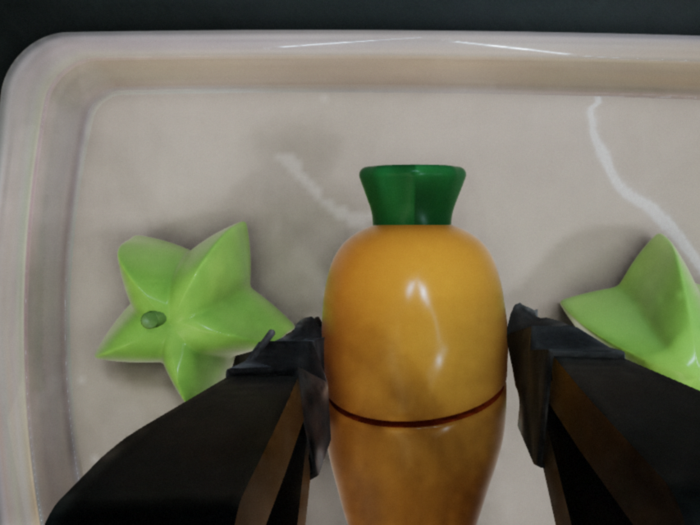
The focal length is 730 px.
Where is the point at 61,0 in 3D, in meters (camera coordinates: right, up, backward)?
(-0.078, 0.071, -0.198)

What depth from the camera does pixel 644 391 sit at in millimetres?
100

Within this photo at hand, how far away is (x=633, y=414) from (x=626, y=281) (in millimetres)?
99

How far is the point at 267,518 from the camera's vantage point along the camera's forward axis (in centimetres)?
9.1

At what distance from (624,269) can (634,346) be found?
0.135 ft

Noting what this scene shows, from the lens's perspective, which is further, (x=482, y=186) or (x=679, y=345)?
(x=482, y=186)

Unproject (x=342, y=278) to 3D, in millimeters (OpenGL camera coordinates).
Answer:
(-1, -3, -134)

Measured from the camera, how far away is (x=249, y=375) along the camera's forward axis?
0.387 feet

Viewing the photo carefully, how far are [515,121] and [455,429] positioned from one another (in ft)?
0.310

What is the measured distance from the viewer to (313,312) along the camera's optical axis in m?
0.195

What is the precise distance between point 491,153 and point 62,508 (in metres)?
0.144

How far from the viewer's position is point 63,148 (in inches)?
7.56

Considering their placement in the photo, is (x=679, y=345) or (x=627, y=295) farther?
(x=627, y=295)

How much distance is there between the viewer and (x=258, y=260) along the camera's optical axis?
19.5 cm

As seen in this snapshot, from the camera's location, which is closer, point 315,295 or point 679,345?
point 679,345

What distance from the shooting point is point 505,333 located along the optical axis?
0.137m

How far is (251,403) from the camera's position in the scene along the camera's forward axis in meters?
0.105

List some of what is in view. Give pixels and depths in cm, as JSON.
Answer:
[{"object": "orange toy carrot", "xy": [397, 289], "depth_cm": 12.7}]
